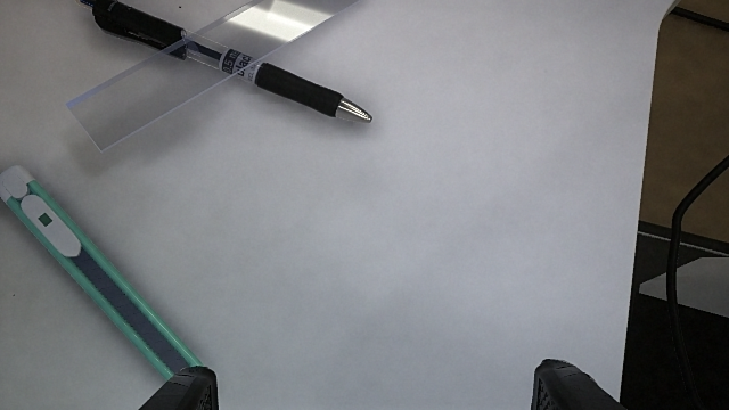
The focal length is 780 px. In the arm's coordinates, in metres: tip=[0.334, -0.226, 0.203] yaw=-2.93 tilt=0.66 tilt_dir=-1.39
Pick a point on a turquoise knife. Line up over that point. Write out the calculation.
Turquoise knife: at (74, 239)
Going straight down, the gripper lands: below the picture
Offset right in the picture ≈ -0.113 m
Offset up in the picture ≈ 0.084 m
Picture right, in the arm's axes = (cos(yaw), sin(yaw)) = (cos(-2.93), sin(-2.93)) = (-0.978, -0.210)
Picture up, in the arm's axes = (-sin(yaw), cos(yaw)) = (0.210, -0.978)
Move = offset right × picture right + offset up × picture up = -0.113 × (-0.978, -0.210) + 0.084 × (0.210, -0.978) = (0.128, -0.058) m
Goal = tip + move = (0.334, -0.226) + (0.128, -0.058) = (0.462, -0.284) m
Length of the move = √(0.128² + (-0.058)²) = 0.141 m
Lined up before moving (within 0.02 m)? 0.141 ≥ 0.02, so no
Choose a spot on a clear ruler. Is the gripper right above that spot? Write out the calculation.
Clear ruler: at (250, 43)
Going straight down, the gripper lands: below the picture
Offset right in the picture ≈ -0.044 m
Offset up in the picture ≈ 0.174 m
Picture right, in the arm's axes = (cos(yaw), sin(yaw)) = (cos(-2.93), sin(-2.93)) = (-0.978, -0.210)
Picture up, in the arm's axes = (-sin(yaw), cos(yaw)) = (0.210, -0.978)
Move = offset right × picture right + offset up × picture up = -0.044 × (-0.978, -0.210) + 0.174 × (0.210, -0.978) = (0.080, -0.161) m
Goal = tip + move = (0.334, -0.226) + (0.080, -0.161) = (0.414, -0.387) m
Length of the move = √(0.080² + (-0.161)²) = 0.180 m
Lined up (within 0.02 m)? 0.180 ≥ 0.02, so no
